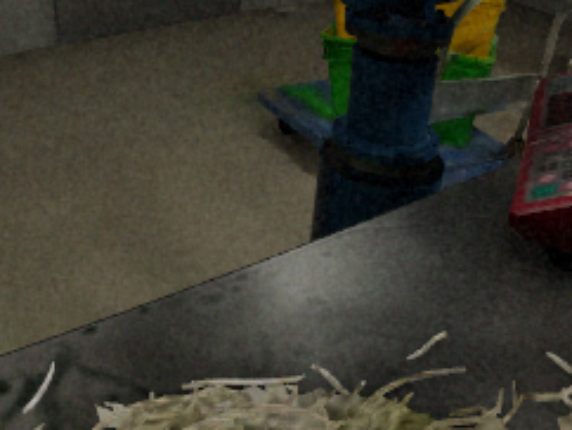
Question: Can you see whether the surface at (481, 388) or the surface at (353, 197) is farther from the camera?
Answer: the surface at (353, 197)

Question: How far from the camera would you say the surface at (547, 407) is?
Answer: 0.261 m

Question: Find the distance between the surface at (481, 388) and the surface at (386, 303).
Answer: 0.073 m

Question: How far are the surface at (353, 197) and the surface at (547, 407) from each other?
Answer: 0.440 m

